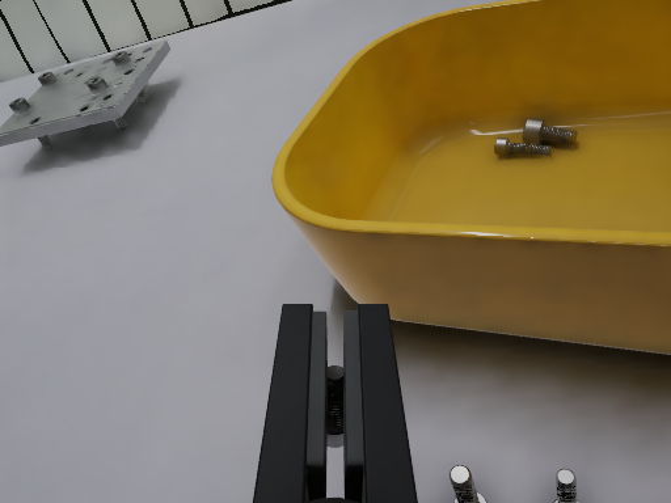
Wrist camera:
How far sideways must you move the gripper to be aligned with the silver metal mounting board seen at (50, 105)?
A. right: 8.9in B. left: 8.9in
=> B
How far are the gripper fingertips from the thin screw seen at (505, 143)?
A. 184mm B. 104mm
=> A
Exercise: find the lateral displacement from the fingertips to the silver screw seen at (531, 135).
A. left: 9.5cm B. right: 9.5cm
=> B
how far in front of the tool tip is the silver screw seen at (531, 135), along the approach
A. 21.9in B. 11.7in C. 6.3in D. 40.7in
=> C
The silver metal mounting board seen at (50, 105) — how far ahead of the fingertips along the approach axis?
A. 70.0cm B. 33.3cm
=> B
